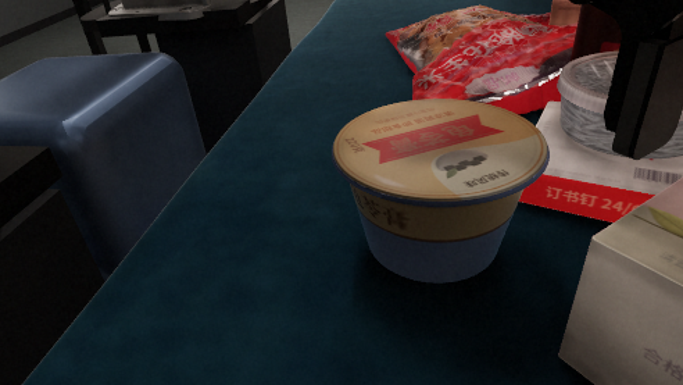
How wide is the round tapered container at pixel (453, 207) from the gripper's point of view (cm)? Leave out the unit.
7.2
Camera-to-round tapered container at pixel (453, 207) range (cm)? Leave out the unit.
15.2
